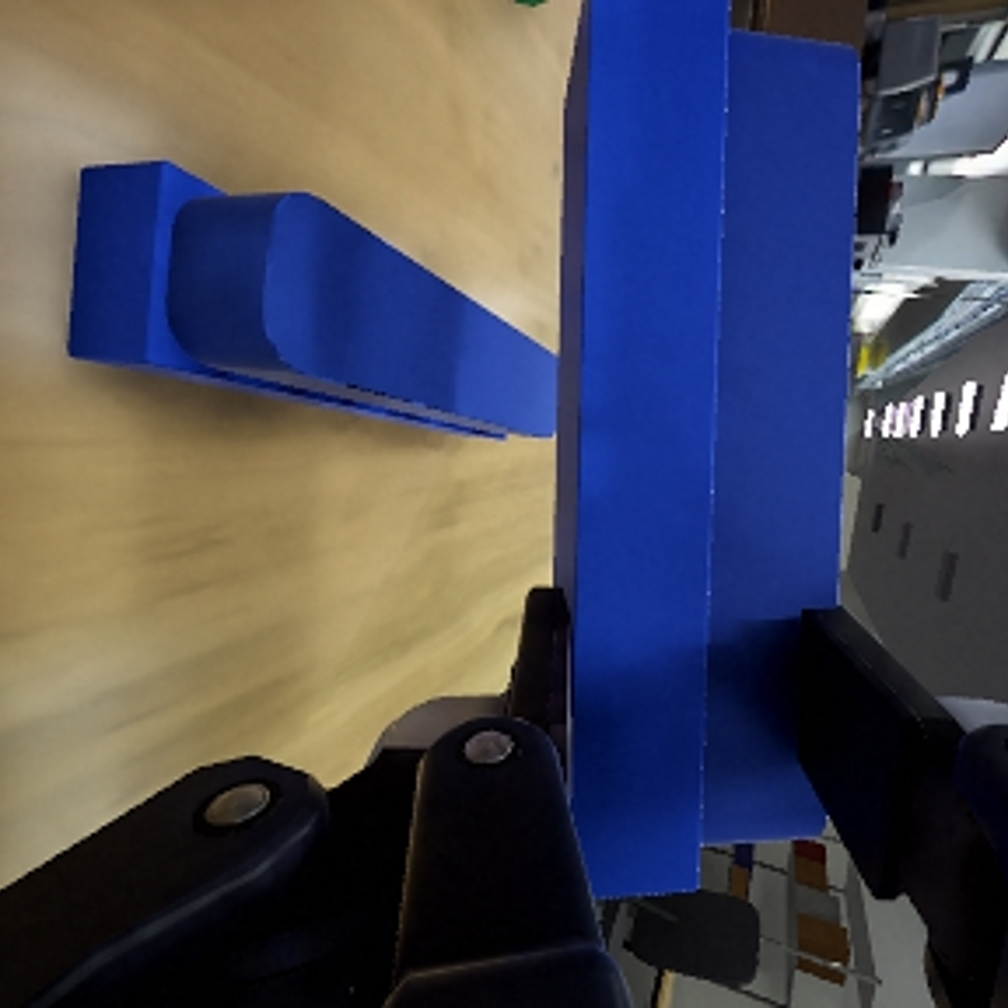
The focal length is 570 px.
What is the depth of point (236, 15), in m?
0.113
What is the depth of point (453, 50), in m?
0.179
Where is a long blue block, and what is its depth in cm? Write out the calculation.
Location: (761, 134)
Endpoints: (556, 446), (842, 456)
Apparent span = sqrt((842 - 556)^2 + (456 - 446)^2) = 286 px
Real span: about 4.3 cm
Depth = focal length * real span / apparent span = 570 * 4.3 / 286 = 8.6 cm
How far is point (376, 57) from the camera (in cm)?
14.9
